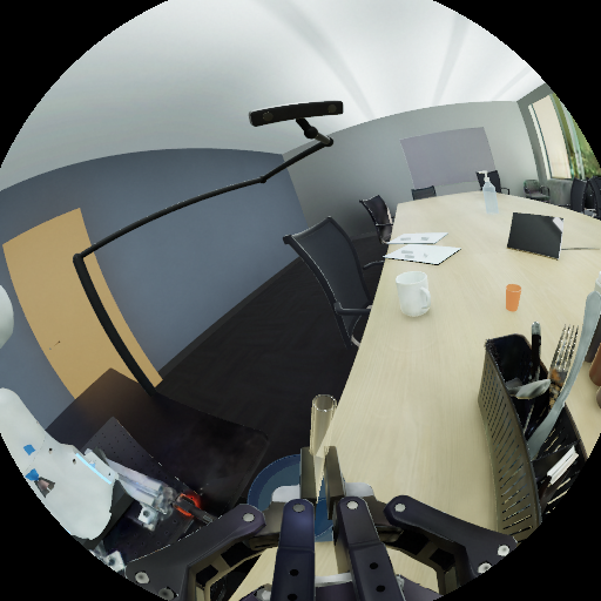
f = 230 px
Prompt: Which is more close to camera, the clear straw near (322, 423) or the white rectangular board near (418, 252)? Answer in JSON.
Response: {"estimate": "clear straw"}

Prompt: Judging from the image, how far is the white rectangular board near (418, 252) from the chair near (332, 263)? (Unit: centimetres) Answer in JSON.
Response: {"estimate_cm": 38.8}

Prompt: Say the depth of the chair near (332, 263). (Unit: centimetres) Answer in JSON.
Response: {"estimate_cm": 100.6}

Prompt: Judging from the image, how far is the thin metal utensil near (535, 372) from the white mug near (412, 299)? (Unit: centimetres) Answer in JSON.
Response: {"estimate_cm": 36.4}

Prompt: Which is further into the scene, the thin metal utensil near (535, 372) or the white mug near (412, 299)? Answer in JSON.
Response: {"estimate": "white mug"}

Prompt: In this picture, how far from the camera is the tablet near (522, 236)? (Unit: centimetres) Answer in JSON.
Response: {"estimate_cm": 53.3}

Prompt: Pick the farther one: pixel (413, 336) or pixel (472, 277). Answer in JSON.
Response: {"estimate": "pixel (472, 277)"}

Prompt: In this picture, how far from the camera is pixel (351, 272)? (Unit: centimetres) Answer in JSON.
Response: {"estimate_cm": 111.5}

